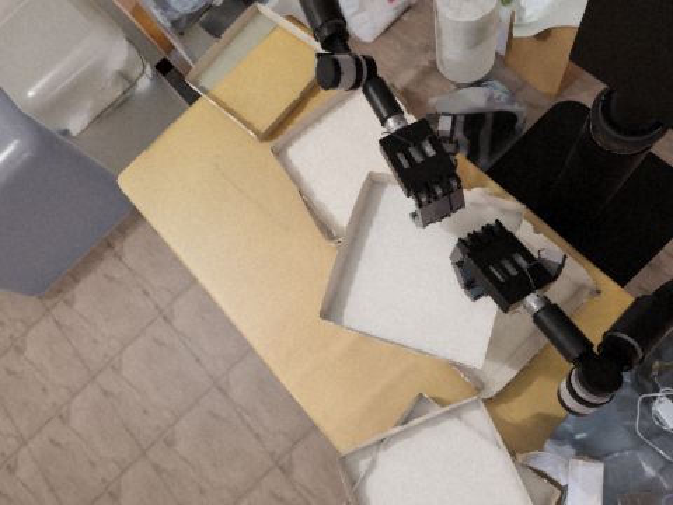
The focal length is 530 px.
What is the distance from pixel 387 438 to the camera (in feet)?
3.895

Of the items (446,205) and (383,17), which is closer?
(446,205)

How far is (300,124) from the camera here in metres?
1.455

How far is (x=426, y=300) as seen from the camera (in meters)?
1.098

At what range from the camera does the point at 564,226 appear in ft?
5.597

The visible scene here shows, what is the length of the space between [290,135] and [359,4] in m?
1.218

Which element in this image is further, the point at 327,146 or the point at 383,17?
the point at 383,17

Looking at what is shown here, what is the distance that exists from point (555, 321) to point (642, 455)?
45.3cm

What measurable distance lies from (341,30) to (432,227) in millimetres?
442

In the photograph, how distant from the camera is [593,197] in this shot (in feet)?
4.766

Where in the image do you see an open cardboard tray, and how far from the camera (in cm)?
(216, 63), 170.5 cm

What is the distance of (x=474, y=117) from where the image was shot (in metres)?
1.888

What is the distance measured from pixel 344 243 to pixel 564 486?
682mm

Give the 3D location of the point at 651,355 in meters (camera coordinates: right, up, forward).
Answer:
(0.724, -0.237, 1.225)

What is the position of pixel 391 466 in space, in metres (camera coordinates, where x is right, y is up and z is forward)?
(0.122, -0.470, 1.173)

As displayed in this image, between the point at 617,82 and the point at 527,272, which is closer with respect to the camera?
the point at 527,272

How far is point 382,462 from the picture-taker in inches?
46.41

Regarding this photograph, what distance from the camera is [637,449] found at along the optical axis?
3.549 feet
